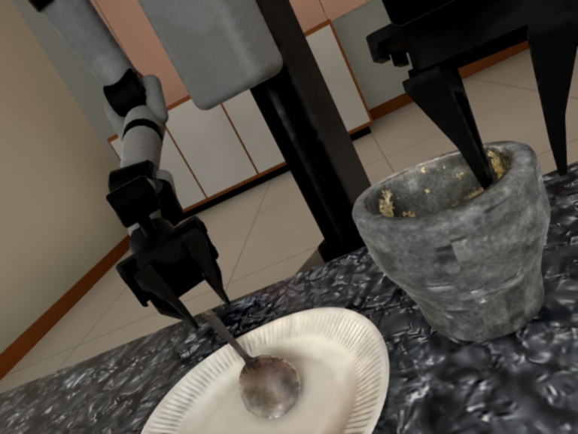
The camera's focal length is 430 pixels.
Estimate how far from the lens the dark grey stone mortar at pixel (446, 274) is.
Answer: It's about 224 millimeters away.
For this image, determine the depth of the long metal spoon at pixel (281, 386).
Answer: Around 283 millimeters.
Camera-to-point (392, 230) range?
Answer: Looks like 228 millimeters.
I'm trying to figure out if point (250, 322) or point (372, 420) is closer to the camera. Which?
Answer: Should be point (372, 420).
